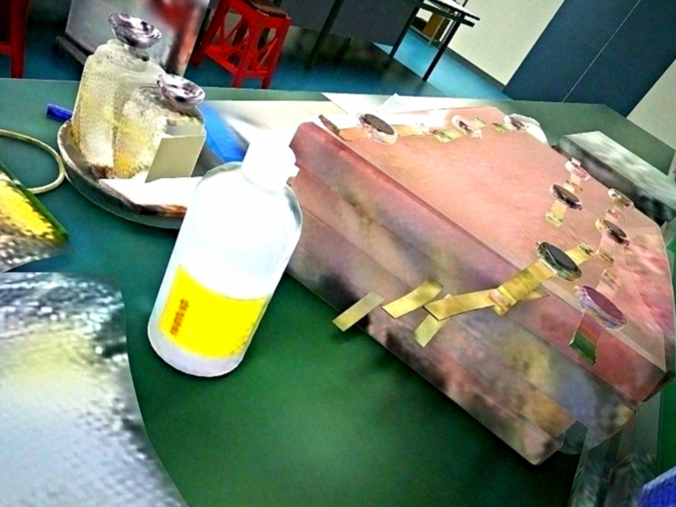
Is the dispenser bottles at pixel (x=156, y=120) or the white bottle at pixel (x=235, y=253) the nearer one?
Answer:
The white bottle.
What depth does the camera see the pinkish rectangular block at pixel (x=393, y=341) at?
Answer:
47.1 cm.
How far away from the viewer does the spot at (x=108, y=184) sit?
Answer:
43.0 cm.
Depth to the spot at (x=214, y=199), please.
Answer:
30.0 cm.
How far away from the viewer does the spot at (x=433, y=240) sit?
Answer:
40.8 cm.
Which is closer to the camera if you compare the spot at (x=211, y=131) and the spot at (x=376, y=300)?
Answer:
The spot at (x=376, y=300).
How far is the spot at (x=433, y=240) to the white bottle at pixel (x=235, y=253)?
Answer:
16.8 cm.
